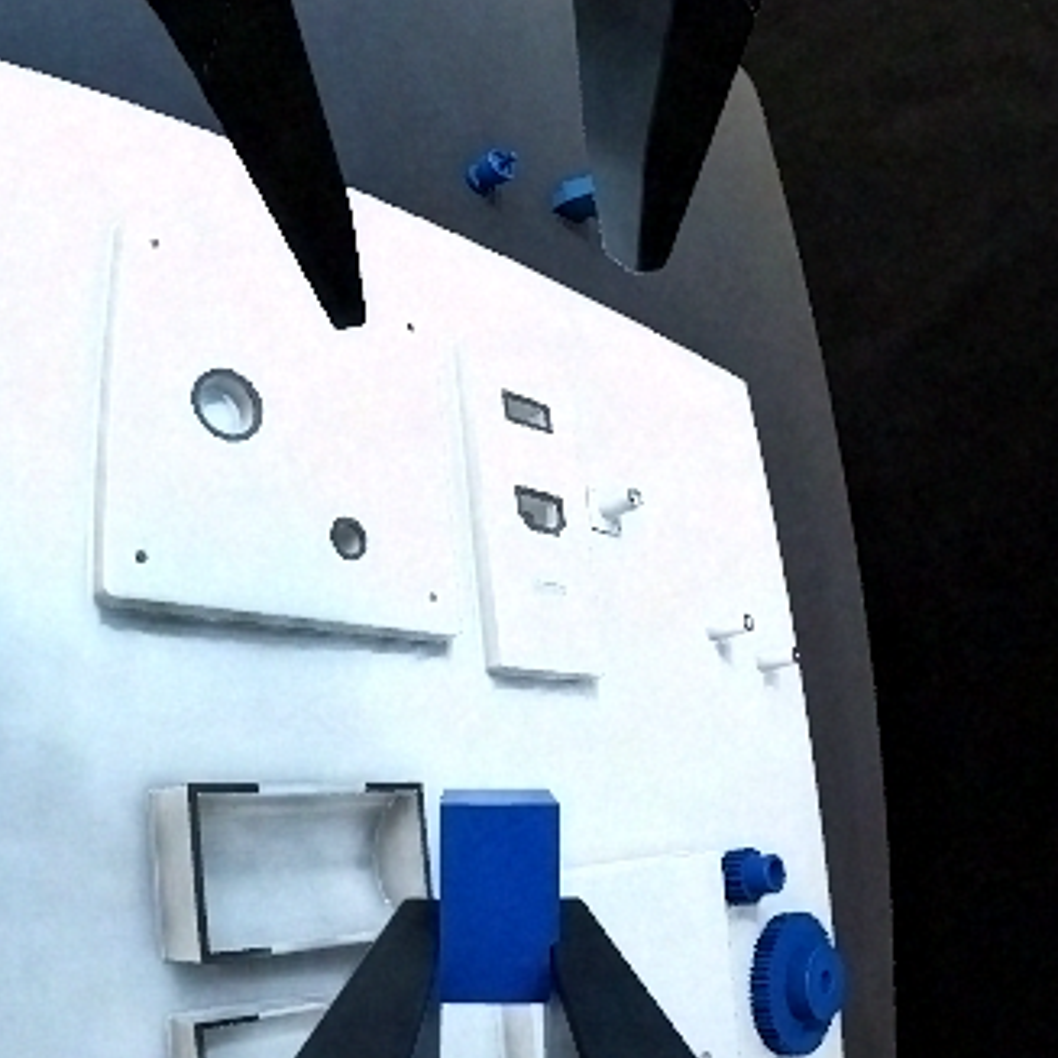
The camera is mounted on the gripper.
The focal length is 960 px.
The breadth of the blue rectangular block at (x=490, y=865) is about 1.2cm.
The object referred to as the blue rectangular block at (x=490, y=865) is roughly 2.3cm long.
